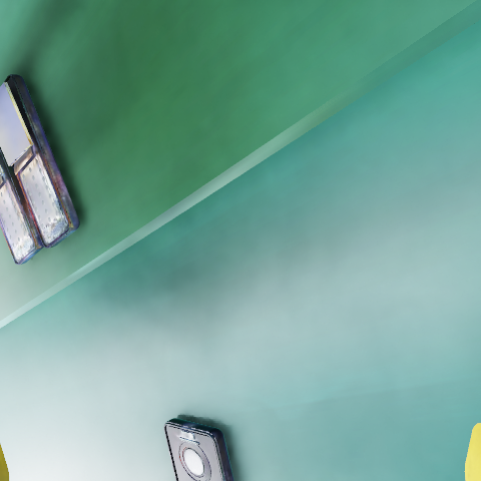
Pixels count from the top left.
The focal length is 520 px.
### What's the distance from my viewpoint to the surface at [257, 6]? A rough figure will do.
~22 centimeters

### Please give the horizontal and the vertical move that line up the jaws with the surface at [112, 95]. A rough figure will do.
6 centimeters to the left; 2 centimeters up

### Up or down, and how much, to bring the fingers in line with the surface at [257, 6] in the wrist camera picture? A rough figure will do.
7 centimeters up

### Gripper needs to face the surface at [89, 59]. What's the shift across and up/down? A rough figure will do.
8 centimeters to the left; 4 centimeters up

